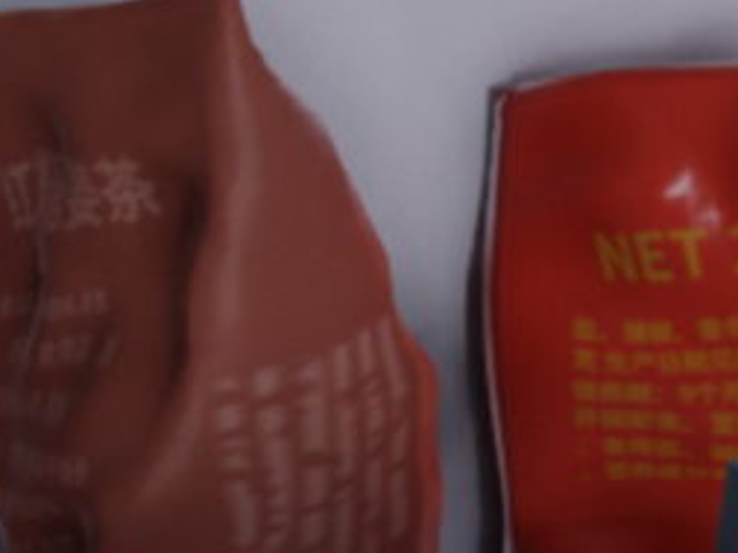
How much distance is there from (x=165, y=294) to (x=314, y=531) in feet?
0.08

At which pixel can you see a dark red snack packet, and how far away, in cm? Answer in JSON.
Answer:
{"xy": [177, 229], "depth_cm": 9.5}

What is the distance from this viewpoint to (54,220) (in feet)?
0.33

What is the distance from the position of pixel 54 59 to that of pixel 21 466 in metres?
0.04

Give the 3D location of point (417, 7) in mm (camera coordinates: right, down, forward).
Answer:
(5, -31, 130)

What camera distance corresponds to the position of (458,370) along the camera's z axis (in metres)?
0.14

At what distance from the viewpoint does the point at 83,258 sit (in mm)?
98

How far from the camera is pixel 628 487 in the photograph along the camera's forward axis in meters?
0.14

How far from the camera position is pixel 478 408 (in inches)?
5.62

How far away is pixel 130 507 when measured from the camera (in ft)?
0.29

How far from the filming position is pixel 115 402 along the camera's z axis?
92mm

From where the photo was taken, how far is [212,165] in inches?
3.51

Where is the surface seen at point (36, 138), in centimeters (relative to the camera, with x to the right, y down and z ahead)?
(-3.2, -1.3, 10.7)
